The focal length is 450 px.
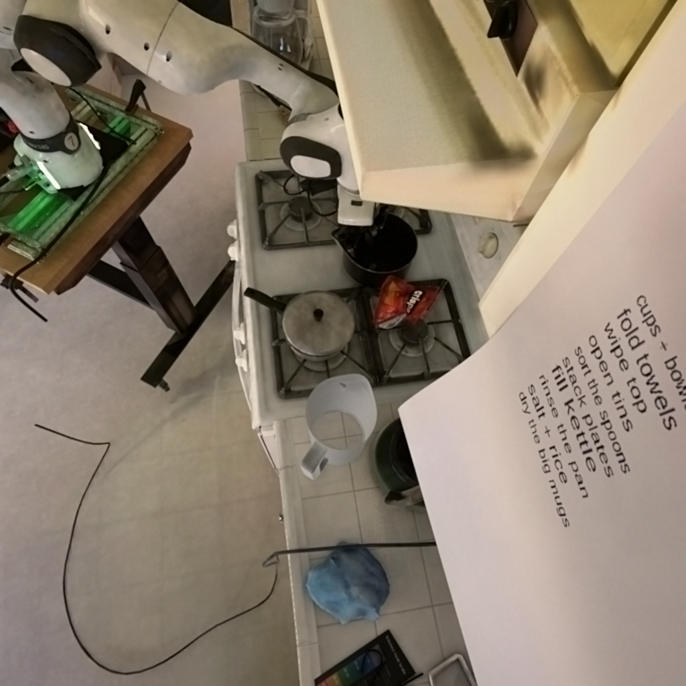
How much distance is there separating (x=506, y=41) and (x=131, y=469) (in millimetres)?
1883

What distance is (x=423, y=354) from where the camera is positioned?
1038 millimetres

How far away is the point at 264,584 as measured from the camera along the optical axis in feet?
5.424

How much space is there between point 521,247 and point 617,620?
1.107 feet

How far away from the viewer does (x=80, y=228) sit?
3.714 feet

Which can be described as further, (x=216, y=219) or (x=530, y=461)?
(x=216, y=219)

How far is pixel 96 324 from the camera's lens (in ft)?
6.746

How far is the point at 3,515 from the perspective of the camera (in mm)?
1718

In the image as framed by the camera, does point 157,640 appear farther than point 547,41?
Yes

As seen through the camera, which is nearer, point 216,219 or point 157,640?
point 157,640

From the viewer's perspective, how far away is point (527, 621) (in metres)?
0.510

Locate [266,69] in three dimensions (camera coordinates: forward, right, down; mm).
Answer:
(744, -126, -454)

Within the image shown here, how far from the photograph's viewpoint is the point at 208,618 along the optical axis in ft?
5.261

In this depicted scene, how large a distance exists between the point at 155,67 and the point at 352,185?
343 mm

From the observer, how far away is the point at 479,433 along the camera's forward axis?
57.7cm

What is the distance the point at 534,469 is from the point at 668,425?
0.661 ft

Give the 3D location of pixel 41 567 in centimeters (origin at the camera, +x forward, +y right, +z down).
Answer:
(165.2, -110.8, 82.5)
